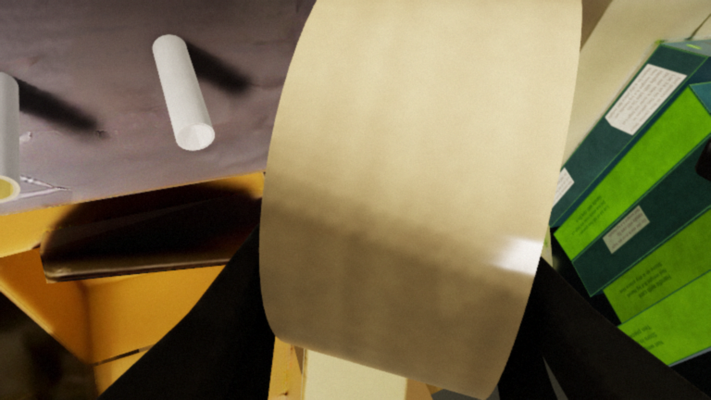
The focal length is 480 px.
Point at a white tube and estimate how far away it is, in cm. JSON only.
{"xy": [191, 106], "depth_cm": 35.6}
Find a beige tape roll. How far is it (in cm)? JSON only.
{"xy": [379, 108], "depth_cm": 7.8}
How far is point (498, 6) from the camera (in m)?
0.084
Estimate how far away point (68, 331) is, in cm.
99.5
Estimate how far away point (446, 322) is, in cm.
8.1
